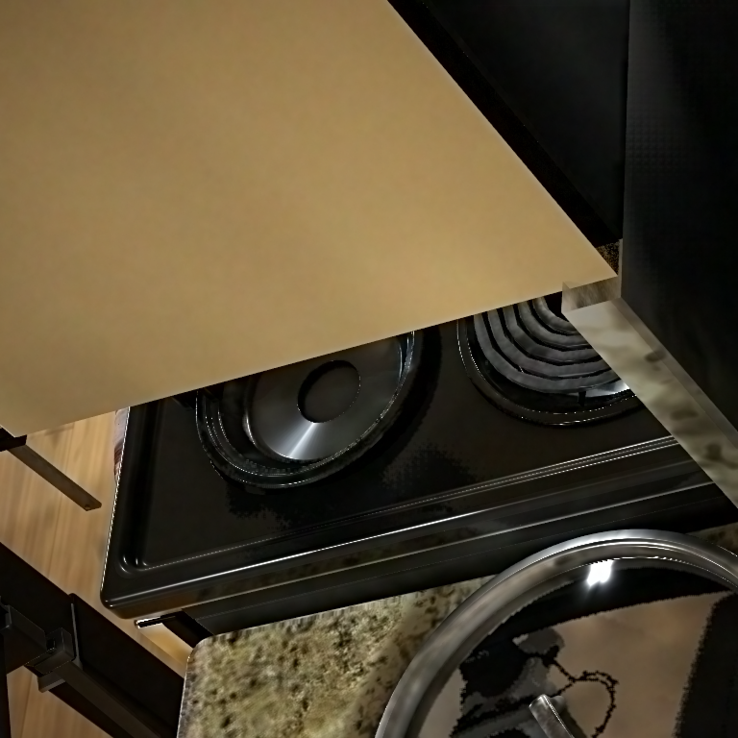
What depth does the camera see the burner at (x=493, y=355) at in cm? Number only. 182.0
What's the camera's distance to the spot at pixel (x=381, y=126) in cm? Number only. 101.8
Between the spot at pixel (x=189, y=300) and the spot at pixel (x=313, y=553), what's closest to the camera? spot at pixel (x=189, y=300)
